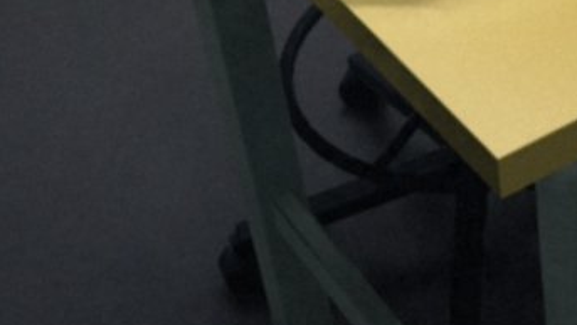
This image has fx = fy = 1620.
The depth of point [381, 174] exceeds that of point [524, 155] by 99.2 cm.
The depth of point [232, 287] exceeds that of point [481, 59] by 123.5 cm.
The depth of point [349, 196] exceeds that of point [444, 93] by 120.1 cm.
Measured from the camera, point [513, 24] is 90.1 cm away.
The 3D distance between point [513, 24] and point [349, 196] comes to 117.6 cm.
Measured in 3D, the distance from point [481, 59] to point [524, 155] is 7.4 cm.
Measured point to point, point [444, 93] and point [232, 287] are 127.5 cm apart.
